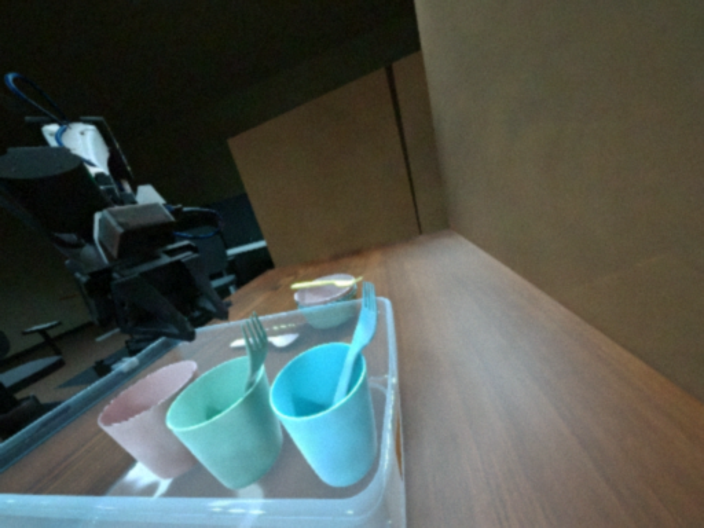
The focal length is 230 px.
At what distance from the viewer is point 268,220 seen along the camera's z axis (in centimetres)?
101.5

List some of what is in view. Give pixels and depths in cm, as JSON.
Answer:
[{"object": "light blue fork", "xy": [366, 325], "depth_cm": 19.4}, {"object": "green cup", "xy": [223, 417], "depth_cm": 16.6}, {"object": "green fork", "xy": [260, 348], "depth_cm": 17.0}, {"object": "blue cup", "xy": [301, 385], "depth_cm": 20.7}]

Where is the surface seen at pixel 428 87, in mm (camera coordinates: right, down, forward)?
(259, -600, 781)

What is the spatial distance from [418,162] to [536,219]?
0.62 meters

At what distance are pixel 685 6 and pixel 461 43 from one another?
1.421 feet

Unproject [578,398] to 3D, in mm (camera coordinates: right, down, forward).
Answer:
(193, 114, 196)

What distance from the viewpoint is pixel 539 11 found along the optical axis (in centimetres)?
24.7

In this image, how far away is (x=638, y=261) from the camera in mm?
196

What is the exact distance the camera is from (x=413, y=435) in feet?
0.67

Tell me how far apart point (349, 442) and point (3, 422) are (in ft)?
1.70

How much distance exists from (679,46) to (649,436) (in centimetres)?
25.6

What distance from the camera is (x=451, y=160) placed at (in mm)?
693

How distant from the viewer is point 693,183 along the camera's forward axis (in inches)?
5.88

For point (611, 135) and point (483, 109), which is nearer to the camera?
point (611, 135)

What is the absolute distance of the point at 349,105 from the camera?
83.4 centimetres

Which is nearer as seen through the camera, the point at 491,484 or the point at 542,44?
the point at 491,484

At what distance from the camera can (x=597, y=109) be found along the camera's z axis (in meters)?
0.20

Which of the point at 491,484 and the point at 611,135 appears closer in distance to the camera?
the point at 491,484
